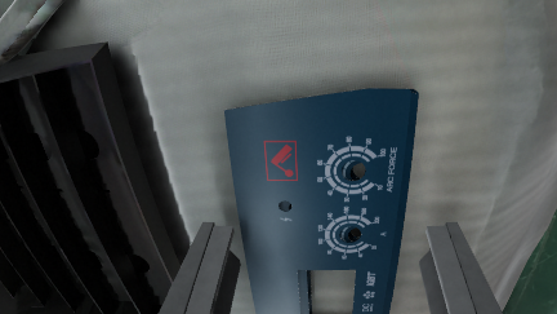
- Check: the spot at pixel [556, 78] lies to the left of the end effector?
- no
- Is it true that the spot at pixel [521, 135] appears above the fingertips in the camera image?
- Yes.
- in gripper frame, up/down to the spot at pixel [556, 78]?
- In the gripper's frame, the spot at pixel [556, 78] sits relative to its pointing line, up or down, at 0.062 m up.
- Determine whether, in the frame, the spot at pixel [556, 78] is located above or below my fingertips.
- The spot at pixel [556, 78] appears above the fingertips in the frame.
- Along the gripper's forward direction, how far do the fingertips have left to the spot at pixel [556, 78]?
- Depth-wise, along the approach, the spot at pixel [556, 78] lies in front of the fingers by 0.014 m.
